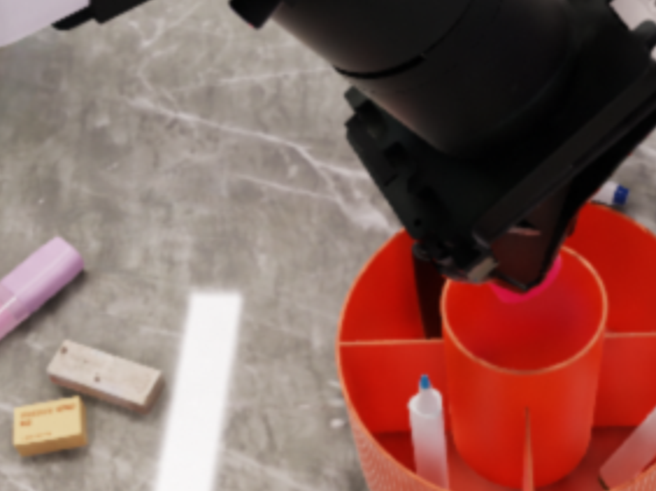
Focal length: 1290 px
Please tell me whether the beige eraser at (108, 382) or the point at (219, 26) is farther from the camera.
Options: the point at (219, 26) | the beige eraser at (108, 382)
the point at (219, 26)
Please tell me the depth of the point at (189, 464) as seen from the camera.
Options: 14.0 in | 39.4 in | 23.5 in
23.5 in
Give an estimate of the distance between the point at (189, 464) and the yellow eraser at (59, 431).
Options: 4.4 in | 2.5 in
2.5 in
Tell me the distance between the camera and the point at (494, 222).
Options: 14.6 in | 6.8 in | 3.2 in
14.6 in
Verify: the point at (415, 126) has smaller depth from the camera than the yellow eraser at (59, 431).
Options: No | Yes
Yes
